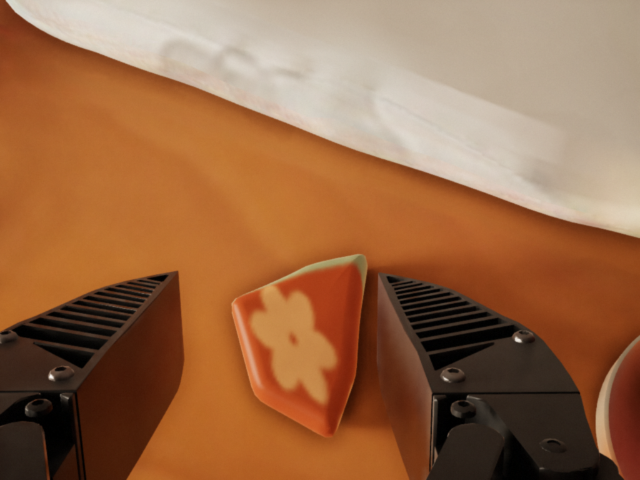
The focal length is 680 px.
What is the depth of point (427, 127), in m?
0.205
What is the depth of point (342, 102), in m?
0.206
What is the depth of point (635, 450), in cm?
15.8
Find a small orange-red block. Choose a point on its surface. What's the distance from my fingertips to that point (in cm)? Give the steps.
Where the fingertips would meet: pixel (280, 320), depth ≈ 16.7 cm
Small orange-red block: pixel (320, 337), depth ≈ 18.1 cm
Forward = object depth − fingertip depth = 18.1 − 16.7 = 1.4 cm
Right of the fingertips ≈ 1.0 cm
Down from the fingertips ≈ 0.6 cm
Total distance = √(forward² + right² + down²) = √(1.4² + 1.0² + 0.6²) = 1.8 cm
